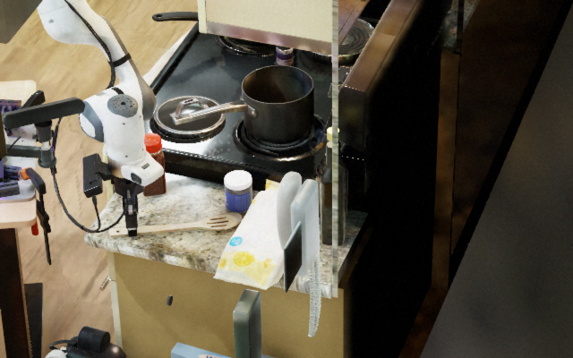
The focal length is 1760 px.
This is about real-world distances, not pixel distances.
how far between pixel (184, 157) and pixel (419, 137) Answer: 74 cm.
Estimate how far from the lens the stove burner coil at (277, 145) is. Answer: 426 cm.
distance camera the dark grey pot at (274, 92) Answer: 438 cm.
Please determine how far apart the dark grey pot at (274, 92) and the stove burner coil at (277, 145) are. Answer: 18 cm.
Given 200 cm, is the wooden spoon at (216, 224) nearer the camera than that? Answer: No.
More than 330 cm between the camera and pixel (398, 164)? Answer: Yes.
